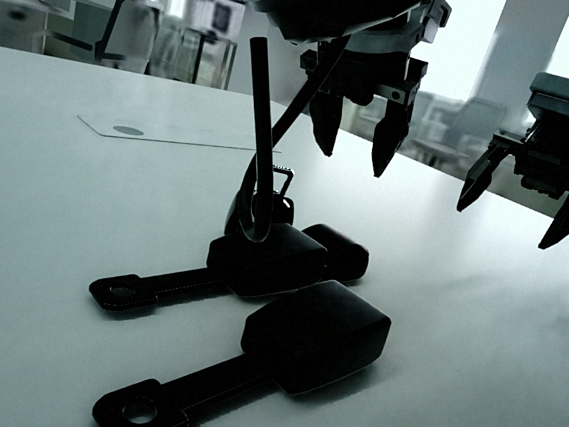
How far do you reckon the white rectangular panel at pixel (113, 125) is from the black seat belt buckle at pixel (325, 341) (centimetres)? Roughly is fine. Tell me briefly.
50 cm or so.
farther from camera: the white rectangular panel at pixel (113, 125) or the black seat belt buckle at pixel (325, 341)? Answer in a sentence.
The white rectangular panel lies farther out.
How far off is point (355, 181) from whoever took this picture (centimetres)? Roughly is fine. Tell me briefly.
About 73 cm from the camera.
Report the depth value at point (465, 313). Use centimetres. Roughly is fine. Answer in a sentence.
The camera is 39 cm from point (465, 313).
Along the viewing direction, how far away is point (66, 203) (centimetres)? Roughly is fine. Tell me briefly.
38 cm.
If you measured straight from point (406, 85) to point (465, 313) with a ruler, what would you get (centimetres)? Roughly is fine. Answer in a sentence.
The distance is about 20 cm.
Depth estimate for point (77, 273), please. Use centimetres. Roughly is fine. Tell me briefly.
Maybe 29 cm.
Give me the direct distance from point (66, 203) to point (93, 256). Use centimetres. Roughly is fine. Answer in a sentence.
That's roughly 9 cm.
